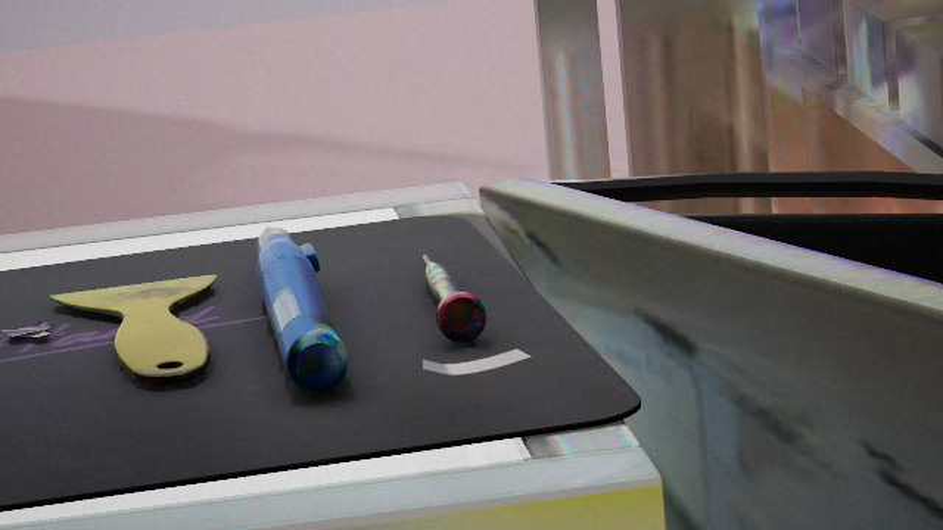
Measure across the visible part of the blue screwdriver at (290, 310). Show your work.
True size ≈ 2.0 cm
Endpoints: (269, 317), (325, 299)
Size in pixels = sqrt((325 - 269)^2 + (317 - 299)^2) = 59 px
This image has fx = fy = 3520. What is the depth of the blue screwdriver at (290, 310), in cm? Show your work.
Distance from the camera = focal length * true size / size in pixels = 3520 * 2.0 / 59 = 119.3 cm
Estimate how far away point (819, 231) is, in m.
2.381
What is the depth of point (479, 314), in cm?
112.3
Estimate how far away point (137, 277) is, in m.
1.255
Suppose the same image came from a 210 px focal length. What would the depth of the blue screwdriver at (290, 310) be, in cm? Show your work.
Distance from the camera = focal length * true size / size in pixels = 210 * 2.0 / 59 = 7.1 cm
